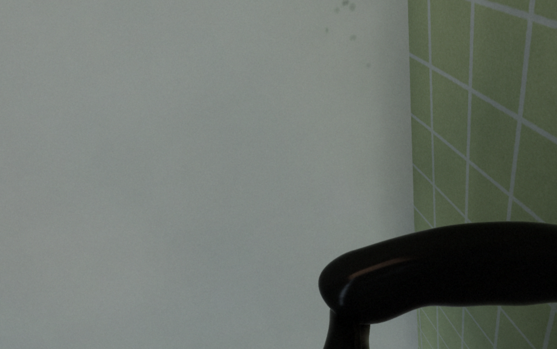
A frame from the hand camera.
the spot at (471, 221) depth estimate (cm): 27.7
the silver pot at (516, 252) depth from viewpoint (cm): 9.1
camera-to-spot at (401, 241) distance (cm): 9.8
distance camera to the spot at (523, 99) (cm): 19.1
distance camera to the spot at (504, 20) (cm): 18.7
sensor-to-spot at (507, 109) distance (cm): 20.4
